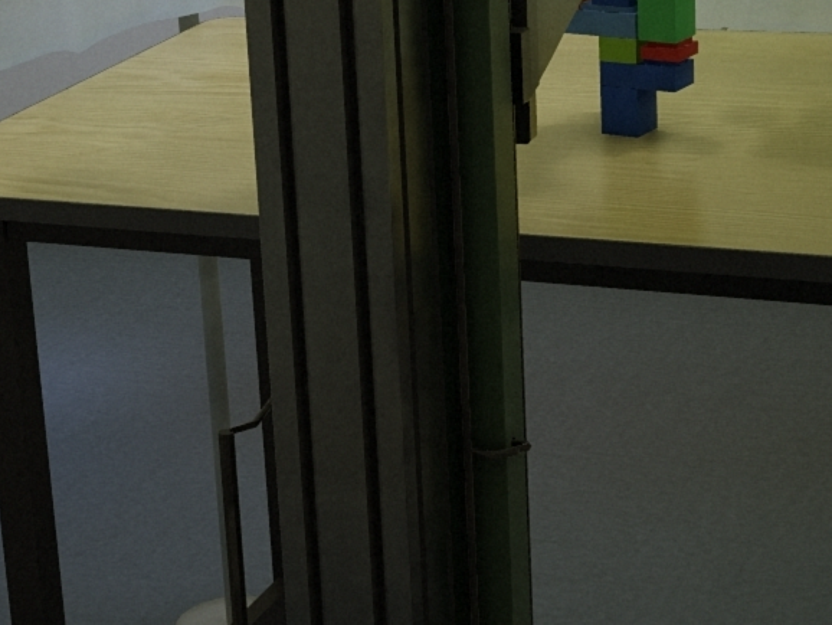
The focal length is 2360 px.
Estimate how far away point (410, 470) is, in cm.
131.5
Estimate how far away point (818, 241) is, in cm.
153.4
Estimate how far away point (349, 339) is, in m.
1.30
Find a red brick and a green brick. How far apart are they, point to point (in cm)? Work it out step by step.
Red brick: pixel (655, 48), depth ≈ 177.5 cm
Green brick: pixel (664, 13), depth ≈ 176.3 cm
Gap in the image plane ≈ 2.5 cm
Depth gap = 177.5 - 176.3 = 1.2 cm
Distance = √(gap in the image plane² + depth gap²) = √(2.5² + 1.2²) = 2.8 cm
